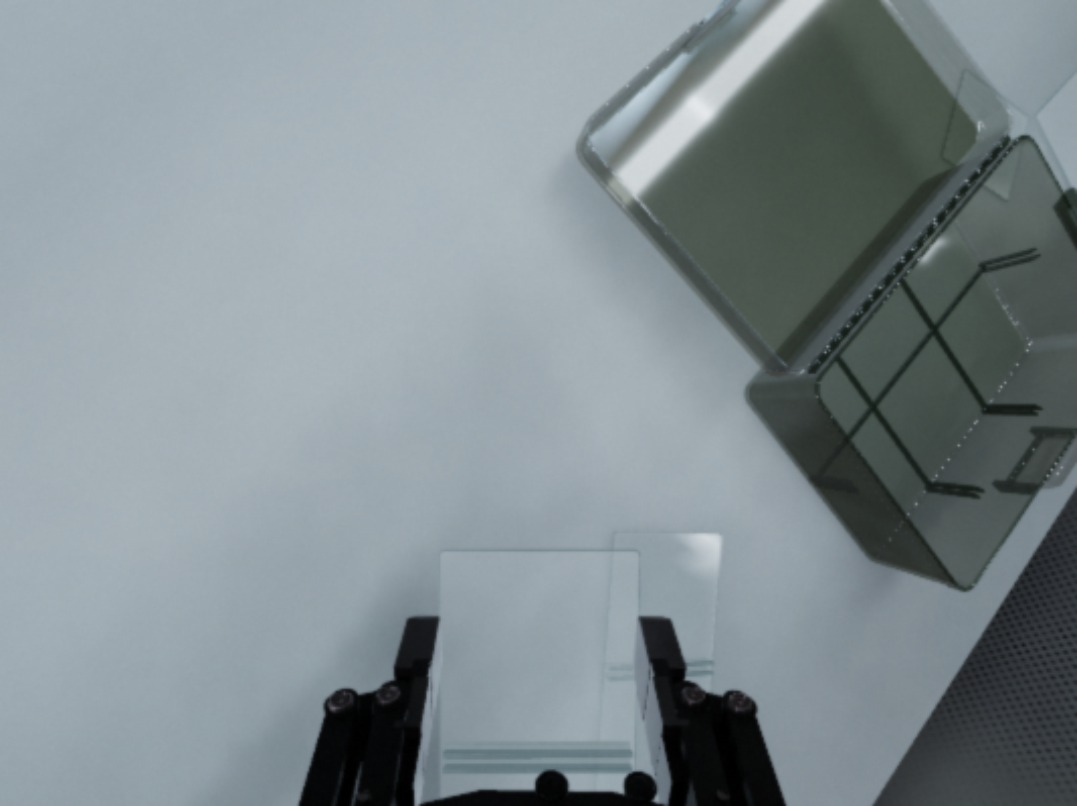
Question: What does the grey clear plastic box at 914,376 measure lengthwise?
Answer: 24.5 centimeters

Question: What distance is the grey clear plastic box at 914,376 from the camera at?
Answer: 33.3 centimeters

